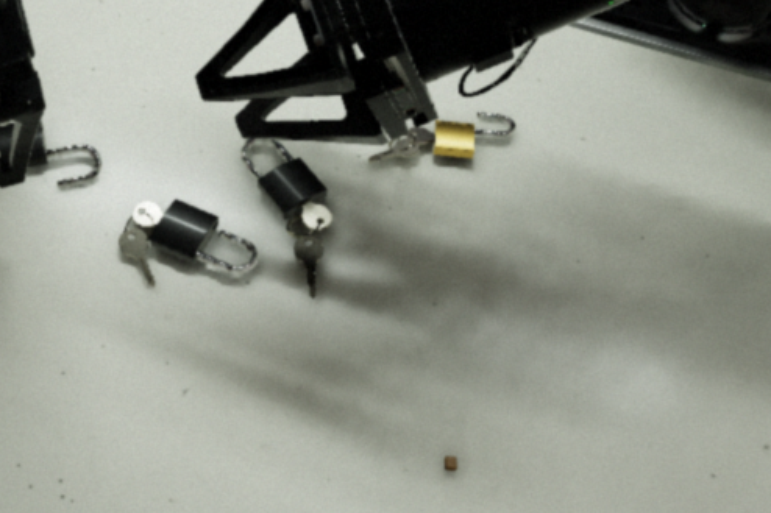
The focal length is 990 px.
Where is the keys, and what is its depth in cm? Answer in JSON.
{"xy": [138, 247], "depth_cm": 57.5}
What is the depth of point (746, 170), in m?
0.605
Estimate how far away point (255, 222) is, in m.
0.590
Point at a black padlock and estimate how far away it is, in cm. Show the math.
Position in the image: (181, 237)
Opposite edges: (199, 260), (217, 216)
Apparent size = √((217 - 199)² + (260 - 216)²) = 48 px
Real size ≈ 2.9 cm
Depth = focal length · real size / apparent size = 990 · 2.9 / 48 = 59.8 cm
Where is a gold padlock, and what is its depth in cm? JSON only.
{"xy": [459, 139], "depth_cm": 60.6}
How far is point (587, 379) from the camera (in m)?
0.532
